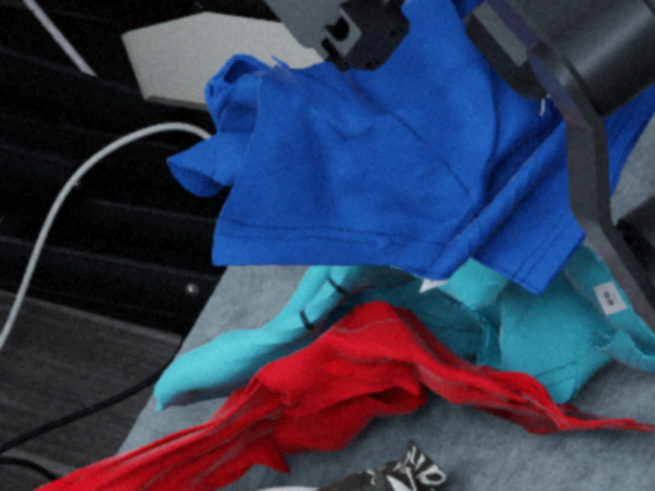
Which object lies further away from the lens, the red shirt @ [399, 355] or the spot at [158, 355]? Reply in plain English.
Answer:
Farther: the spot at [158, 355]
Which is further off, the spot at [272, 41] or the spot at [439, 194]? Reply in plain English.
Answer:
the spot at [272, 41]
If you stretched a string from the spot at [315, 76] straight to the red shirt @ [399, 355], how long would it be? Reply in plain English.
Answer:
About 19 centimetres.
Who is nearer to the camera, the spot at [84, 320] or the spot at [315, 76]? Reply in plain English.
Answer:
The spot at [315, 76] is closest.
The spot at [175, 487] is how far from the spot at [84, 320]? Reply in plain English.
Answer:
~129 centimetres
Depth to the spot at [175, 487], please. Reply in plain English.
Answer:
Maybe 194 centimetres.
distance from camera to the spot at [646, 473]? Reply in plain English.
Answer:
The camera is 188 centimetres from the spot at [646, 473].
